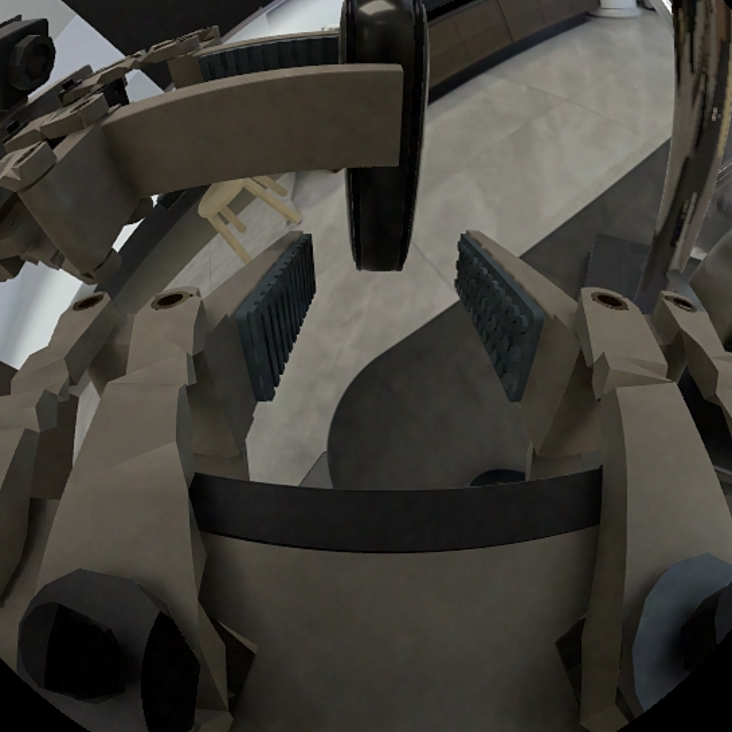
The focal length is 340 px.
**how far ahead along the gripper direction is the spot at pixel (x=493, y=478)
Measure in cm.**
Approximately 1.3 cm.

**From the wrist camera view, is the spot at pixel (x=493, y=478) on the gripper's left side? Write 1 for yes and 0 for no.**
0

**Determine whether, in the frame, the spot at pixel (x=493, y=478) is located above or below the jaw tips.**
Below.

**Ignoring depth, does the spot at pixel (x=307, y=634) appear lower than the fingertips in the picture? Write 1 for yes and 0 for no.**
1.

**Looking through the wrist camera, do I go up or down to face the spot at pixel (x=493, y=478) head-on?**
Down.

